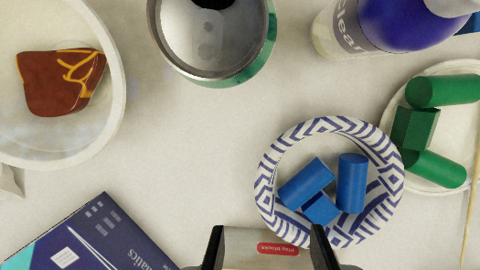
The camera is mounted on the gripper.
Lining my fingers up with the toy steak at column 59, row 78 takes a sideways move of 18.7 centimetres to the left.
From the fingertips, the distance to the skewer at column 475, row 182 comes to 24.6 centimetres.
Laterally, pixel column 386, row 87 lies away from the gripper tips by 12.7 centimetres to the right.
In camera coordinates, the toy steak at column 59, row 78 has a depth of 20.1 centimetres.
Relative to the jaws, the side-to-side position of pixel column 285, row 193 is 2.3 centimetres to the right.
The estimated depth of pixel column 285, row 193 from the camera is 23.0 centimetres.
